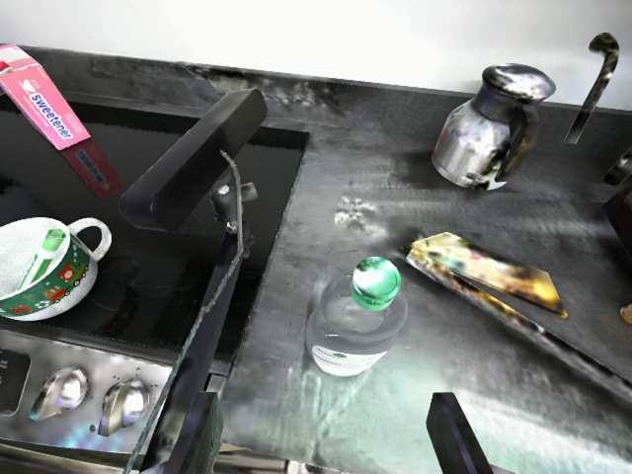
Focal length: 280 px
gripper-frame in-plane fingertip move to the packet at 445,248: 20.7 centimetres right; 8.5 centimetres down
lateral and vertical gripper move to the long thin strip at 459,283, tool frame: 20.7 centimetres right; 11.5 centimetres down
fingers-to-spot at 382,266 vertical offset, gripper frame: 2.1 centimetres up
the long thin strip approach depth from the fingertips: 26.2 centimetres
